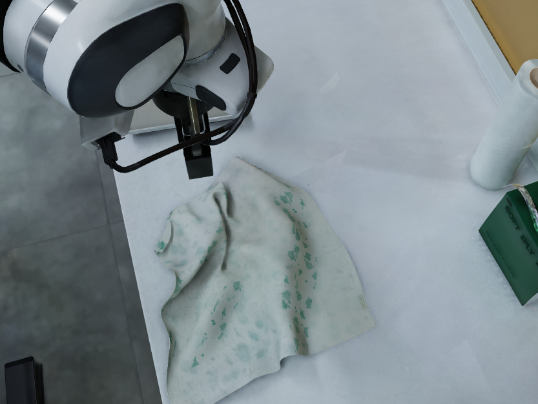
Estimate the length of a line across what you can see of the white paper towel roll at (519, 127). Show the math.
Actual size ~ 6.1 cm
Endpoints: (496, 112), (536, 138)
Size in the image = sqrt((536 - 496)**2 + (138 - 112)**2) = 48 px
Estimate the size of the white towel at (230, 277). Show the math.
Actual size ~ 25.5 cm
Endpoints: (160, 313), (331, 228)
Size in the image = sqrt((331 - 160)**2 + (313 - 228)**2) = 191 px
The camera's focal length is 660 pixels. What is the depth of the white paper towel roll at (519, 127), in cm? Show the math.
Depth = focal length * actual size / size in the image = 660 * 6.1 / 48 = 83.9 cm
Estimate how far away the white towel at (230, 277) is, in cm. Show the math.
Depth = focal length * actual size / size in the image = 660 * 25.5 / 191 = 88.1 cm
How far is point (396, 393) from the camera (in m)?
0.816
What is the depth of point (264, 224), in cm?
89.9
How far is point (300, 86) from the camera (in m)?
1.042
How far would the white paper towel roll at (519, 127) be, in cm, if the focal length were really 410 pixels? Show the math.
Depth = focal length * actual size / size in the image = 410 * 6.1 / 48 = 52.1 cm
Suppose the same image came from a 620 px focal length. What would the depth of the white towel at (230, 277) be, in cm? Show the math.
Depth = focal length * actual size / size in the image = 620 * 25.5 / 191 = 82.8 cm
